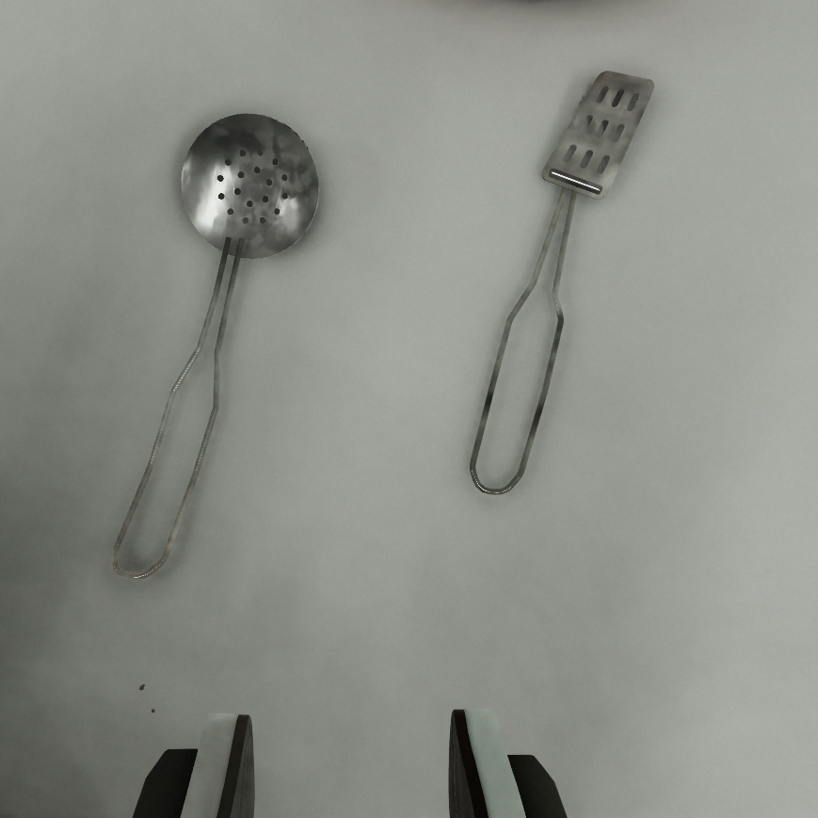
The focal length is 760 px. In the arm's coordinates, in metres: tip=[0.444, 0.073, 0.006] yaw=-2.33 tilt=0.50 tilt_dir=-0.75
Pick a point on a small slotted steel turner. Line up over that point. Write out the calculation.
Small slotted steel turner: pixel (556, 167)
Spot straight below the gripper: (356, 655)
Error right in the image ≈ 0.068 m
Error up in the image ≈ 0.154 m
Image right, in the arm's axes = (cos(yaw), sin(yaw)) = (cos(-2.33), sin(-2.33)) = (-0.688, -0.725)
Image up, in the arm's axes = (-sin(yaw), cos(yaw)) = (0.725, -0.688)
Move = error right × image right + error up × image up = 0.068 × (-0.688, -0.725) + 0.154 × (0.725, -0.688) = (0.065, -0.155) m
Target = tip + move = (0.444, 0.073) + (0.065, -0.155) = (0.509, -0.082) m
Distance to move = √(0.065² + (-0.155)²) = 0.168 m
Lined up to begin with (within 0.02 m)? 0.168 ≥ 0.02, so no
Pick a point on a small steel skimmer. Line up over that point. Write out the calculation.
Small steel skimmer: pixel (204, 178)
Spot straight below the gripper: (356, 655)
Error right in the image ≈ -0.050 m
Error up in the image ≈ 0.147 m
Image right, in the arm's axes = (cos(yaw), sin(yaw)) = (cos(-2.33), sin(-2.33)) = (-0.688, -0.725)
Image up, in the arm's axes = (-sin(yaw), cos(yaw)) = (0.725, -0.688)
Move = error right × image right + error up × image up = -0.050 × (-0.688, -0.725) + 0.147 × (0.725, -0.688) = (0.141, -0.065) m
Target = tip + move = (0.444, 0.073) + (0.141, -0.065) = (0.585, 0.008) m
Distance to move = √(0.141² + (-0.065)²) = 0.155 m
Lined up to begin with (within 0.02 m)? 0.155 ≥ 0.02, so no
